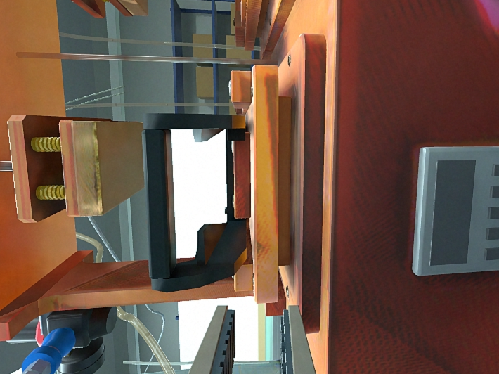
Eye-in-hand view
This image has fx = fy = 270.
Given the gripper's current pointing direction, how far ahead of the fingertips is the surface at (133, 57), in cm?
15 cm
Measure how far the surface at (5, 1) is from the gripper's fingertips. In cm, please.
30 cm
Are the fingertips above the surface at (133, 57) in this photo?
no
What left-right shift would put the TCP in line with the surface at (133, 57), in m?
0.12 m to the left
